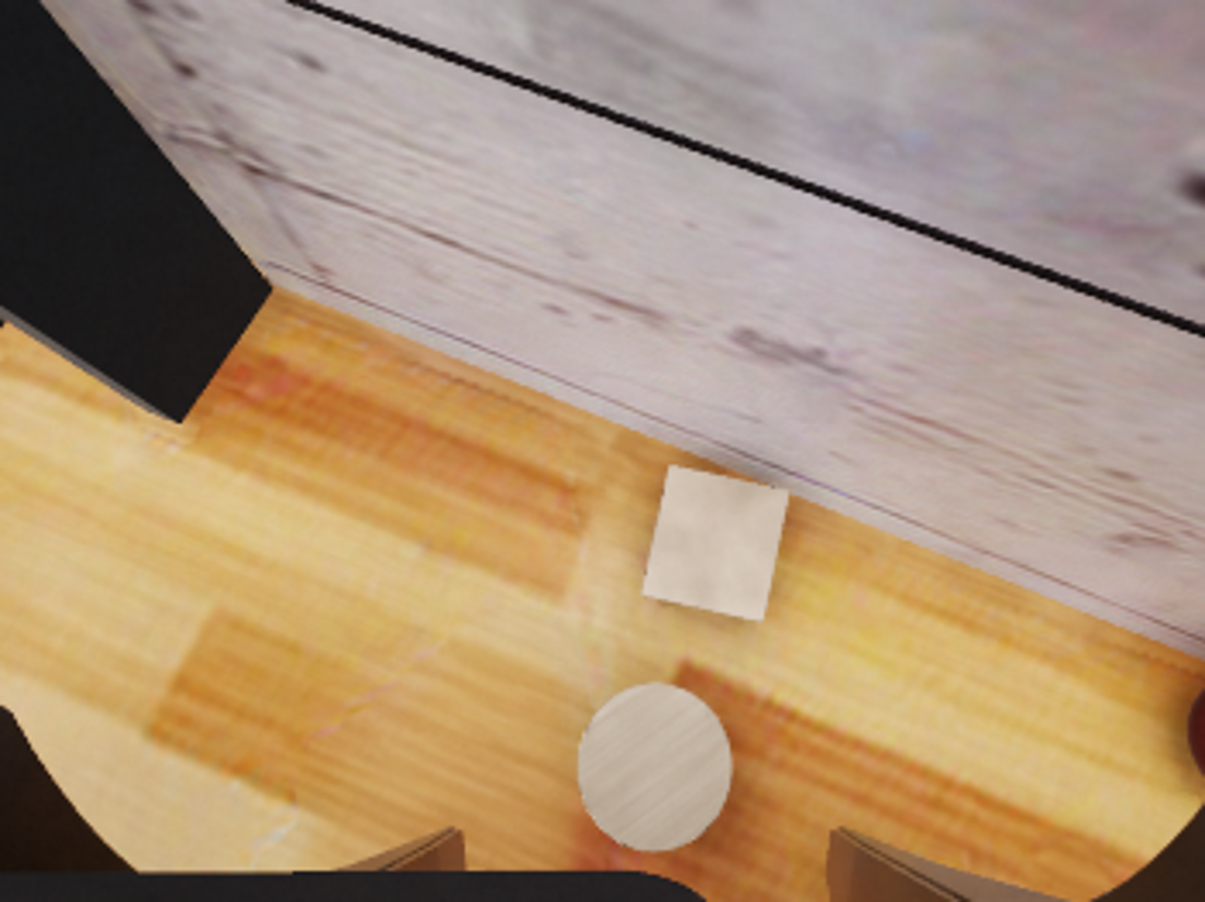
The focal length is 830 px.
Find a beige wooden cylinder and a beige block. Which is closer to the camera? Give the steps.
Beige wooden cylinder: at (642, 786), depth ~ 16.3 cm
Beige block: at (704, 552), depth ~ 19.6 cm
Depths: 16.3 < 19.6
Answer: beige wooden cylinder
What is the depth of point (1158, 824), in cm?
18.9
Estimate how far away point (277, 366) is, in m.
0.224
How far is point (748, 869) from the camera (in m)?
0.184
